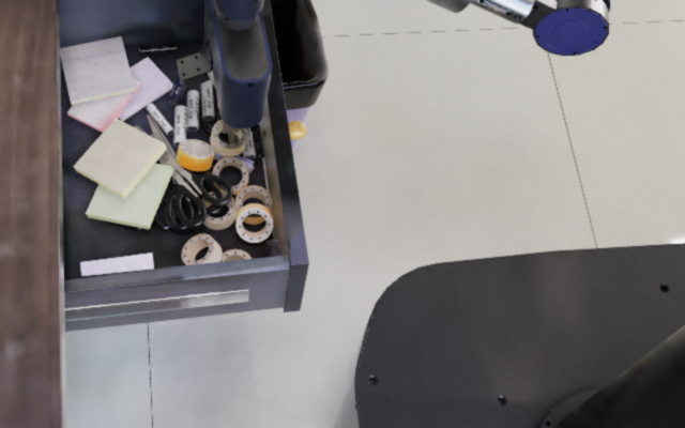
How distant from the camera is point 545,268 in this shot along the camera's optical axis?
1.30 meters

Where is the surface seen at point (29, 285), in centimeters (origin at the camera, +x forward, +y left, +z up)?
(88.7, 28.2, -6.4)

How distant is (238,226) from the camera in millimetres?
1081

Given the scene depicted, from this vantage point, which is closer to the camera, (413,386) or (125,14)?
(125,14)

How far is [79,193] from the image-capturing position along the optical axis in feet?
3.63

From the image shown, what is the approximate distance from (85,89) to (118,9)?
10.0 cm

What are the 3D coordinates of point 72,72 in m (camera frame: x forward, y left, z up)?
(1.152, 0.316, 0.166)

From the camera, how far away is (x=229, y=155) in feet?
3.69

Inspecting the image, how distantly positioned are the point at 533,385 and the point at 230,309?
0.41 metres

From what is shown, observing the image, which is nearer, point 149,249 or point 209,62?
point 209,62

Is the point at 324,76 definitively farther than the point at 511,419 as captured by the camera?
Yes

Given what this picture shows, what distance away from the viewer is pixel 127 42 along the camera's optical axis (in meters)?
1.19

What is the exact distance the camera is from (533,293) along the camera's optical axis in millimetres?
1286

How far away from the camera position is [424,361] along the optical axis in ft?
4.04

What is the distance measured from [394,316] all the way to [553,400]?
22.4cm

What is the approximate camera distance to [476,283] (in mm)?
1284

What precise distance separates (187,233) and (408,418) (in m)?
0.35
